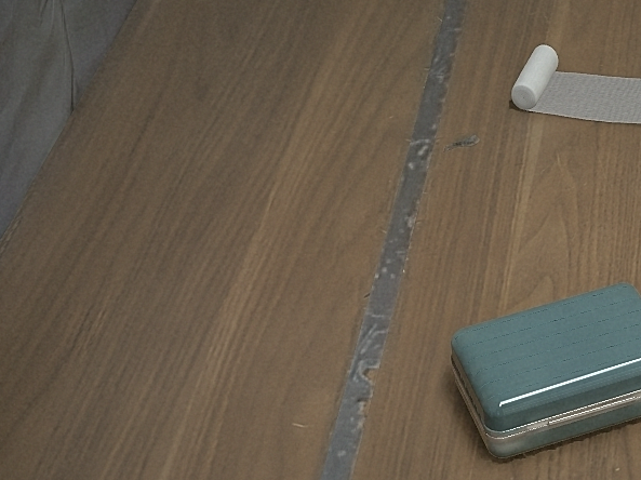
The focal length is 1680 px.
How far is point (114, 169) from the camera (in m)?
1.183
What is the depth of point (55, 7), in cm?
119.7
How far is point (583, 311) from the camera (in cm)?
96.7
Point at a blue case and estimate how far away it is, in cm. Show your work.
Location: (568, 361)
Opposite edges: (546, 303), (586, 433)
Size in pixels = √((586 − 546)² + (433 − 303)²) = 136 px
True size ≈ 8.0 cm
Depth = focal length × true size / size in pixels = 1680 × 8.0 / 136 = 98.8 cm
